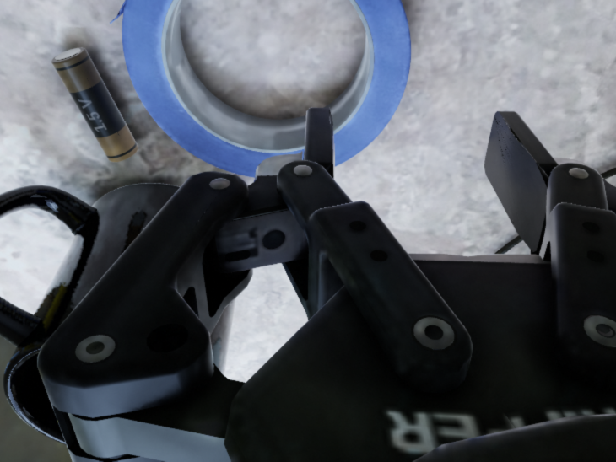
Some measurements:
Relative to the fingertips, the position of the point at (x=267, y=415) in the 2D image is lower.
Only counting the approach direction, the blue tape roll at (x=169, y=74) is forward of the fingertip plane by 4.8 centimetres.
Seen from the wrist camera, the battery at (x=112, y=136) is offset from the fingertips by 11.8 centimetres left.
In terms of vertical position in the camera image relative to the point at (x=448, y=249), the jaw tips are further up.
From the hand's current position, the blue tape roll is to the left.
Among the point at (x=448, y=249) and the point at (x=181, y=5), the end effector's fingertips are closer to the point at (x=181, y=5).
